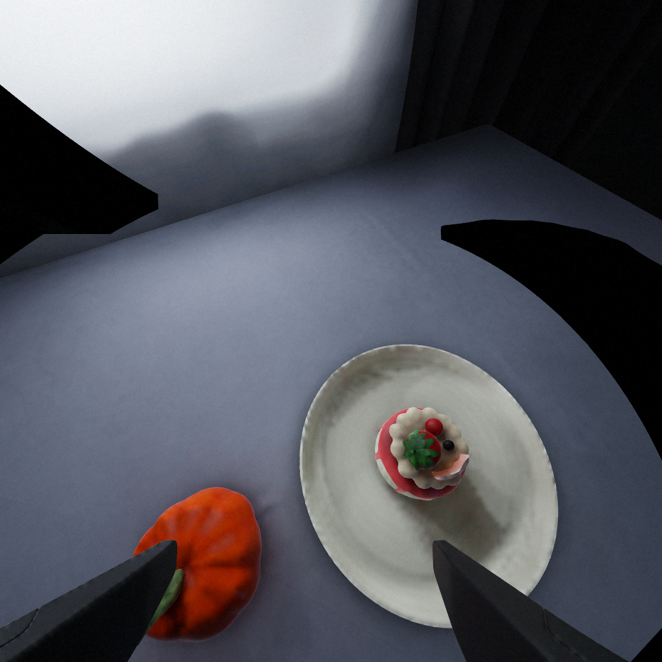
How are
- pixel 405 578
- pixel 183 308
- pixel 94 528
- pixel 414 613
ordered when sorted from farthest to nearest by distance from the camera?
pixel 183 308 > pixel 94 528 > pixel 405 578 > pixel 414 613

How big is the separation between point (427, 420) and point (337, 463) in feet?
0.288

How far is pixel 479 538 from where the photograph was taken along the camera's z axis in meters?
0.203

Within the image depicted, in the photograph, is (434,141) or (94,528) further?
(434,141)

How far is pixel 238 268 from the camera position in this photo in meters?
0.361

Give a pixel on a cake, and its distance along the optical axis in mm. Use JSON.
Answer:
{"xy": [410, 448], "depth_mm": 180}

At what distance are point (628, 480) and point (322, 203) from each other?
0.472m

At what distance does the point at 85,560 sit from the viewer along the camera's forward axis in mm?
204

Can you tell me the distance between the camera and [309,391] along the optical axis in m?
0.270

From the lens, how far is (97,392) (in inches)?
10.76

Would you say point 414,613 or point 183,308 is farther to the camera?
point 183,308

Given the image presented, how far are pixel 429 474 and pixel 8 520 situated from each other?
0.335m

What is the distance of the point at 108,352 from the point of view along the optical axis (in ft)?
0.976

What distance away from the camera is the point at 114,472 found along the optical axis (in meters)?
0.235

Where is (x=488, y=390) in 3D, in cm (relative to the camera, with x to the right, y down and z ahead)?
(14.6, 5.5, 24.8)

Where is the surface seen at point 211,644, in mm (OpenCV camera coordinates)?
(-80, 210, 180)

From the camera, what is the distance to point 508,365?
28.2cm

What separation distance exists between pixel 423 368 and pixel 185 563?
23.5 centimetres
